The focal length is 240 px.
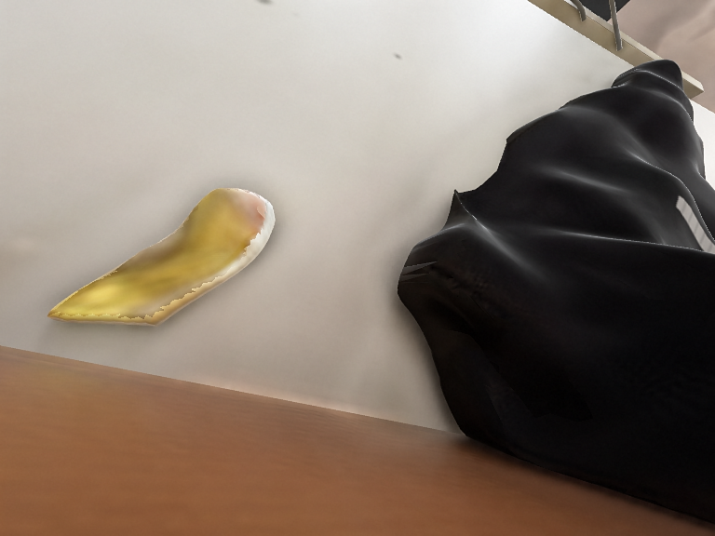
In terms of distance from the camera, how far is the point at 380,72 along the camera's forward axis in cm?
11.1

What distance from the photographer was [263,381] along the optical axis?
0.065 metres

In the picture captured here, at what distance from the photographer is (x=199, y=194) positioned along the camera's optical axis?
0.073 m

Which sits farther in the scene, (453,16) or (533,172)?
(453,16)

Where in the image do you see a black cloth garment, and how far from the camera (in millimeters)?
(602, 185), 97 millimeters

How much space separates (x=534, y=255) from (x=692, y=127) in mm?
189

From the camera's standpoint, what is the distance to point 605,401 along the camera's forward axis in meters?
0.053

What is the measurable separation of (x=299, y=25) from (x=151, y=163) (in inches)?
3.48

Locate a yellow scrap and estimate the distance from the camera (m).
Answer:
[240,219], 0.066 m

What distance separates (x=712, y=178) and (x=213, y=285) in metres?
0.326

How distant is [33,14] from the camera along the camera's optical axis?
7.3cm

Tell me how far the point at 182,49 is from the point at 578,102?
0.208 metres

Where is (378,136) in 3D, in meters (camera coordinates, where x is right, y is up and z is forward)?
(0.009, 0.055, 0.100)

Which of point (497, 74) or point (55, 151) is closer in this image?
point (55, 151)

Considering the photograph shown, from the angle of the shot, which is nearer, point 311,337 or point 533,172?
point 311,337

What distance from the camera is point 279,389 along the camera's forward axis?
0.216ft

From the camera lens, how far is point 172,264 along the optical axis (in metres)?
0.065

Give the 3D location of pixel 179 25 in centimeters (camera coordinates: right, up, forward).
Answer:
(-6.4, 8.8, 8.7)

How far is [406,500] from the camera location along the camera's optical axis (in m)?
0.031
